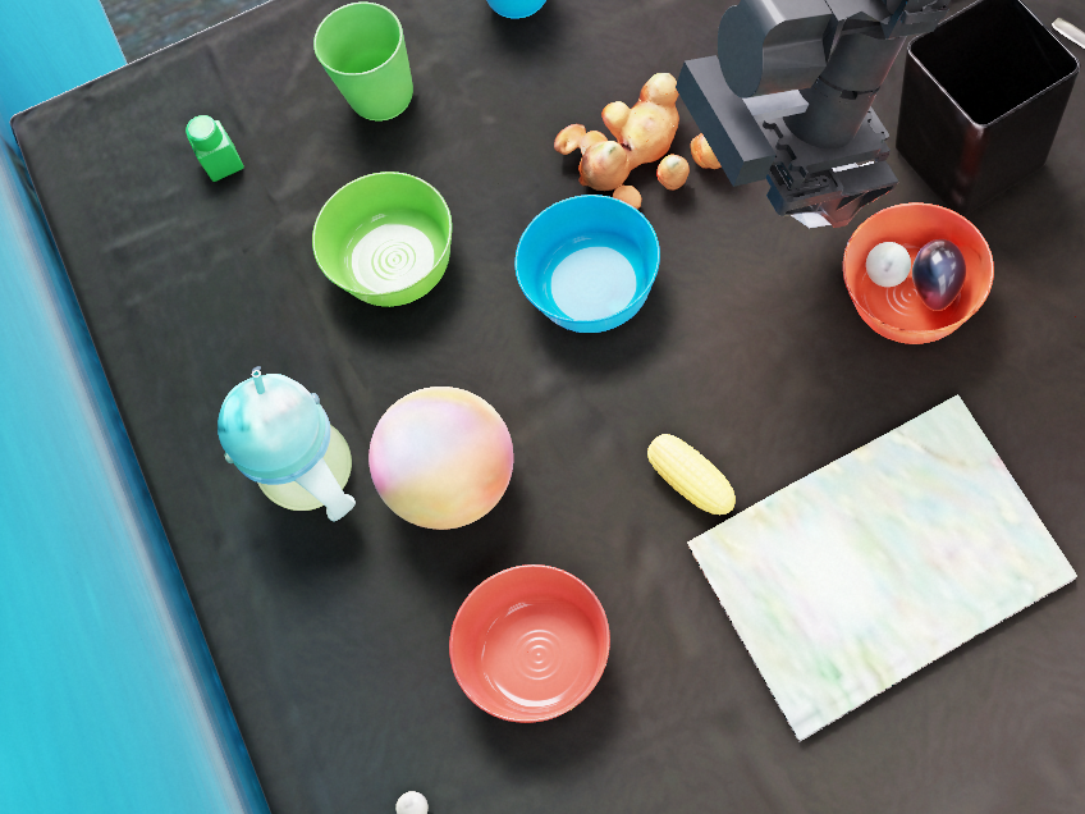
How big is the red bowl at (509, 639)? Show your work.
Actual span ≈ 11.7 cm
Edges: (472, 701), (587, 586)
Span in pixels = √((587 − 472)² + (701 − 586)²) = 163 px
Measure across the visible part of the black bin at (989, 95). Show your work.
Actual span ≈ 15.7 cm
Edges: (908, 163), (1055, 35)
Span in pixels = √((1055 − 908)² + (163 − 35)²) = 195 px
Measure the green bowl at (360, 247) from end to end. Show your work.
Actual span ≈ 11.4 cm
Edges: (312, 238), (451, 238)
Span in pixels = 451 − 312 = 139 px
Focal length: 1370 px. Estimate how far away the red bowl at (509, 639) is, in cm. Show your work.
Depth = focal length × actual span ÷ span in pixels = 1370 × 11.7 ÷ 163 = 98.3 cm
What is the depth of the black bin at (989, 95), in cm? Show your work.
Depth = focal length × actual span ÷ span in pixels = 1370 × 15.7 ÷ 195 = 110.3 cm
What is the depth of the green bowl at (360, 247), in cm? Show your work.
Depth = focal length × actual span ÷ span in pixels = 1370 × 11.4 ÷ 139 = 112.4 cm
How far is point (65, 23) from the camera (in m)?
1.607
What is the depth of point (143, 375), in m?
1.146
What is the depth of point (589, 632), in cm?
103.1
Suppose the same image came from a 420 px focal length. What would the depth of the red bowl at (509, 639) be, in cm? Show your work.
Depth = focal length × actual span ÷ span in pixels = 420 × 11.7 ÷ 163 = 30.1 cm
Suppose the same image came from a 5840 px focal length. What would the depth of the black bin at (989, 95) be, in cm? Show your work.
Depth = focal length × actual span ÷ span in pixels = 5840 × 15.7 ÷ 195 = 470.2 cm
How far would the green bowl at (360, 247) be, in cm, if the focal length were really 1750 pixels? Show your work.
Depth = focal length × actual span ÷ span in pixels = 1750 × 11.4 ÷ 139 = 143.5 cm
